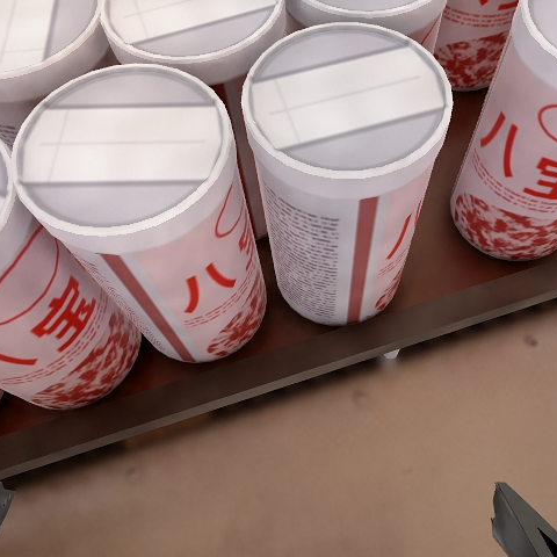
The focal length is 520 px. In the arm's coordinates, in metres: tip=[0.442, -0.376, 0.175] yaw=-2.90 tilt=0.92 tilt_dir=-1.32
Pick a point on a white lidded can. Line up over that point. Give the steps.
White lidded can: pixel (166, 258)
Going straight down, the gripper lands at: (296, 528)
Error right in the image ≈ -0.034 m
Error up in the image ≈ 0.073 m
Image right, in the arm's axes = (cos(yaw), sin(yaw)) = (cos(-2.90), sin(-2.90)) = (-0.971, -0.239)
Image up, in the arm's axes = (-sin(yaw), cos(yaw)) = (0.239, -0.971)
Move = error right * image right + error up * image up = -0.034 * (-0.971, -0.239) + 0.073 * (0.239, -0.971) = (0.050, -0.063) m
New position = tip + move = (0.442, -0.376) + (0.050, -0.063) = (0.492, -0.439) m
Length of the move = sqrt(0.050^2 + (-0.063)^2) = 0.080 m
Lined up already (within 0.02 m)? 0.080 >= 0.02, so no
